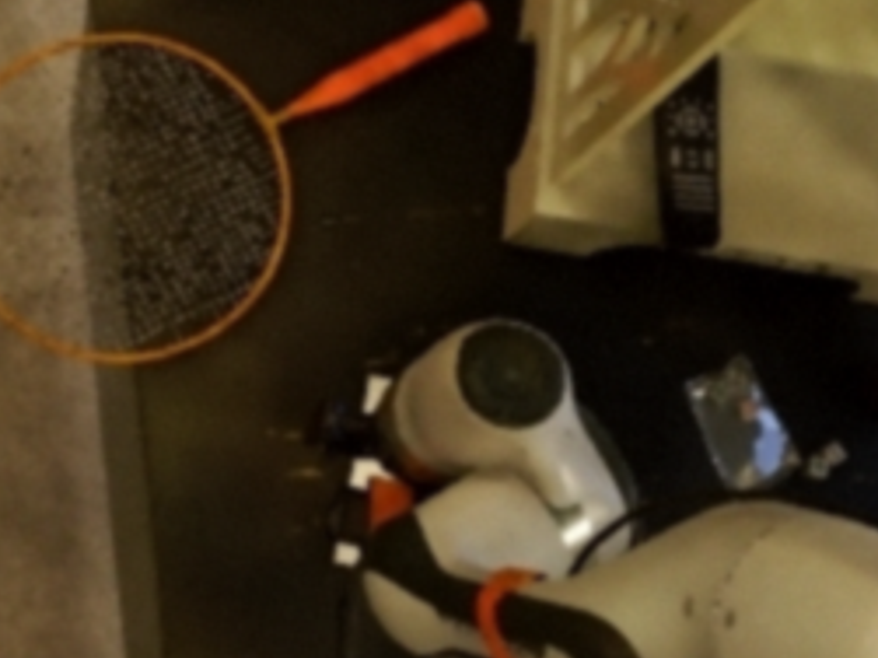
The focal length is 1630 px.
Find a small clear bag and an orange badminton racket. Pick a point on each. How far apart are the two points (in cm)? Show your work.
Small clear bag: pixel (736, 453), depth ≈ 145.7 cm
Orange badminton racket: pixel (348, 85), depth ≈ 145.6 cm
Gap in the image plane ≈ 47.7 cm
Depth gap = 145.7 - 145.6 = 0.1 cm
Total distance = √(gap in the image plane² + depth gap²) = √(47.7² + 0.1²) = 47.7 cm
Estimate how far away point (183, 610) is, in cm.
136.0
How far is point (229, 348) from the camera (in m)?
1.41
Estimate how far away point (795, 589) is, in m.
0.76
